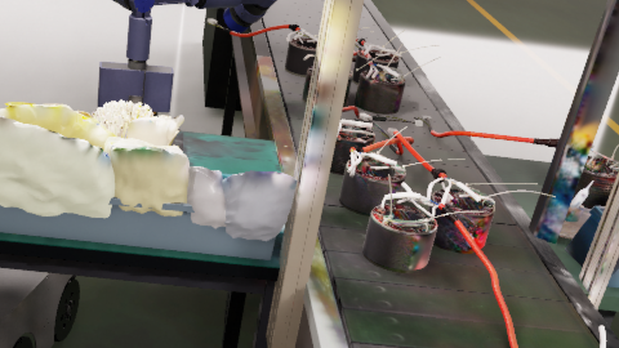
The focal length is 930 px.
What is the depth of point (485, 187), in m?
2.012
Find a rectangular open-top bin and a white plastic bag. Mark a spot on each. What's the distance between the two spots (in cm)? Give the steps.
Rectangular open-top bin: pixel (146, 230), depth ≈ 155.8 cm
White plastic bag: pixel (268, 195), depth ≈ 148.2 cm
Difference in the image plane ≈ 20.5 cm
Depth difference = 155.8 − 148.2 = 7.6 cm
Total distance = √(difference in the image plane² + depth difference²) = √(20.5² + 7.6²) = 21.9 cm
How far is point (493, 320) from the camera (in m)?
1.503
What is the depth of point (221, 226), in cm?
155.3
